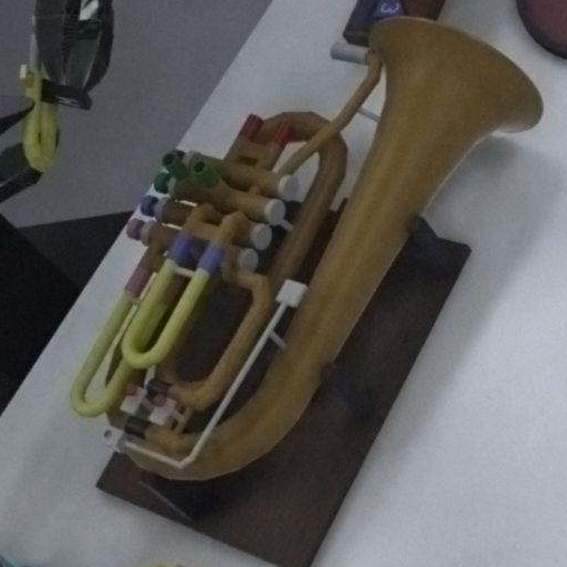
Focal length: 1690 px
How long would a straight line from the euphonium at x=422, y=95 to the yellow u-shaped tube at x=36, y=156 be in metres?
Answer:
0.32 m
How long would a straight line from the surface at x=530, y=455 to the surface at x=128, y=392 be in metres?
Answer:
0.31 m
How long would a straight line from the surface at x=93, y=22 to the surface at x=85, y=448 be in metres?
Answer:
0.39 m
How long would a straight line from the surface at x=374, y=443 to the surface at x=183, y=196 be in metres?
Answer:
0.26 m
